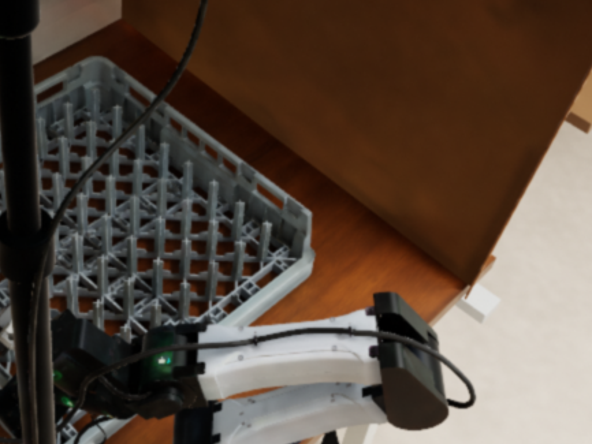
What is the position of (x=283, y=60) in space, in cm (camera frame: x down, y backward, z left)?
(-25.2, -158.0, 1.9)

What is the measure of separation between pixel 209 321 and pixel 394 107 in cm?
40.6

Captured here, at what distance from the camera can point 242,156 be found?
1.649 meters

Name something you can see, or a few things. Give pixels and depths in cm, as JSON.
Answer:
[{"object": "grey dishwasher rack", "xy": [241, 187], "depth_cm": 153.4}, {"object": "black cable", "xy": [204, 6], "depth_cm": 57.5}]

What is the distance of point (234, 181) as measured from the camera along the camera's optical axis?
1.525m

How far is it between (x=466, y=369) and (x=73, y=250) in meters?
1.209

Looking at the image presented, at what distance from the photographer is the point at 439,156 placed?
1.448 m

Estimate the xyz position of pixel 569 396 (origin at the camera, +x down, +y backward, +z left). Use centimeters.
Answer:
(40.0, -231.8, -62.5)

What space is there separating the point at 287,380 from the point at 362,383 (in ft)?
0.246

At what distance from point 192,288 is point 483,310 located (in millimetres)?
1127

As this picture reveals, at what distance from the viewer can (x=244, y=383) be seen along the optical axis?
3.303 ft

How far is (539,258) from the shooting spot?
8.494ft

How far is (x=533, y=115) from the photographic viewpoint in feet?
4.267

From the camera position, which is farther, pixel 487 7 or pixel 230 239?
pixel 230 239

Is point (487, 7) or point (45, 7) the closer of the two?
point (487, 7)

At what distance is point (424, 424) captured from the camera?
3.399 ft

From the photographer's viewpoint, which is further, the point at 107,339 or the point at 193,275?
the point at 193,275

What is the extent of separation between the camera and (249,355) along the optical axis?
0.990 meters
